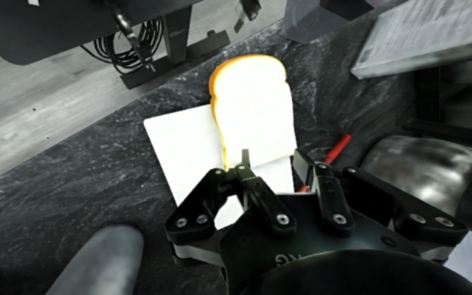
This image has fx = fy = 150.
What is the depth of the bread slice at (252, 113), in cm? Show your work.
Real size ~ 13.1 cm
Edge pixels: (241, 56), (263, 163)
Apparent size = sqrt((263 - 241)**2 + (163 - 56)**2) = 109 px
Distance from the camera = focal length * real size / apparent size = 150 * 13.1 / 109 = 18.0 cm
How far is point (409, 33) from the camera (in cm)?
20.2
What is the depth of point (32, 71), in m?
0.751
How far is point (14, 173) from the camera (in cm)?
16.4
